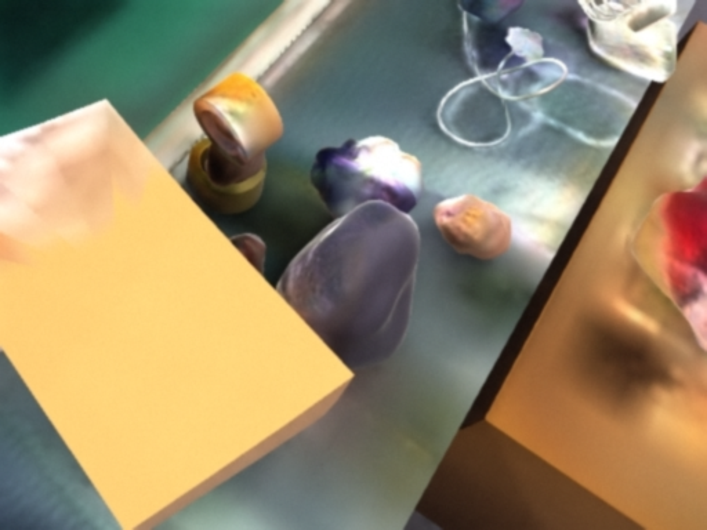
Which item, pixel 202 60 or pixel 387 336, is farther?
pixel 202 60

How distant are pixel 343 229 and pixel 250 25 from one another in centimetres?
39.9

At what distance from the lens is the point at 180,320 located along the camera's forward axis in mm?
372

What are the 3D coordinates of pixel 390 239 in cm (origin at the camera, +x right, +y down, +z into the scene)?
(3.0, -2.1, 53.7)

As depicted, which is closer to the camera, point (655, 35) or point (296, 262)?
point (296, 262)

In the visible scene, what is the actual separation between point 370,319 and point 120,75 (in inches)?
17.21

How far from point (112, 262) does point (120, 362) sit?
0.193 feet

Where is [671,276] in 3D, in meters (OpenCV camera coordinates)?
(0.378, 0.014, 0.781)

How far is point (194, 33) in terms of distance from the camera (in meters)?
0.799

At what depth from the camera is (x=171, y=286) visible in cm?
37.9

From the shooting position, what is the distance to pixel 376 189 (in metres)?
0.685

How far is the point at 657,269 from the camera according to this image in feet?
2.603

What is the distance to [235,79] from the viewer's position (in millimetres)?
573

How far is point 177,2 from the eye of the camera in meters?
0.812

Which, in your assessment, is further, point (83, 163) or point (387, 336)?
point (387, 336)

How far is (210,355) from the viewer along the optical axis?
1.208ft

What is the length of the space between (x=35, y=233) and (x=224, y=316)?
0.118 m
